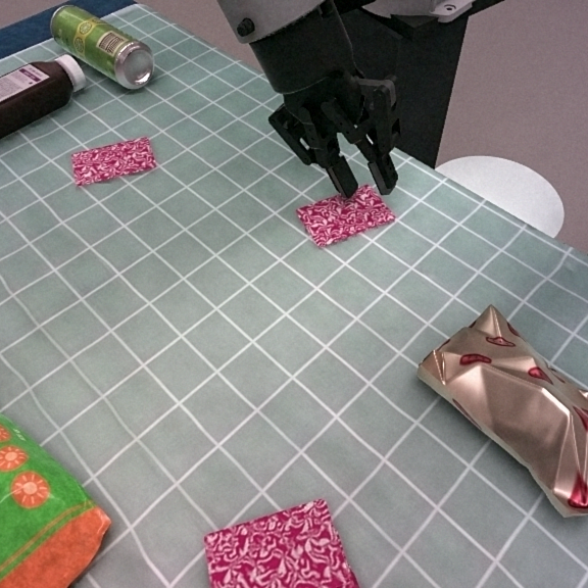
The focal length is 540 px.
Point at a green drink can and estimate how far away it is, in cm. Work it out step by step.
Pixel: (111, 46)
Opposite edges: (90, 65), (113, 26)
Span in pixels = √((113 − 90)² + (65 − 26)²) = 45 px
True span ≈ 5.5 cm
Distance = focal length × true span ÷ span in pixels = 540 × 5.5 ÷ 45 = 66.0 cm
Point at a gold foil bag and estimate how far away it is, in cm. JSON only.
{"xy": [486, 357], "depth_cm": 38.5}
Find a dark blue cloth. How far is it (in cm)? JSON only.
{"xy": [15, 41], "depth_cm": 74.8}
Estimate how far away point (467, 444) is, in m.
0.40
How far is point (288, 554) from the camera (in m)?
0.35
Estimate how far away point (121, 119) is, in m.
0.64
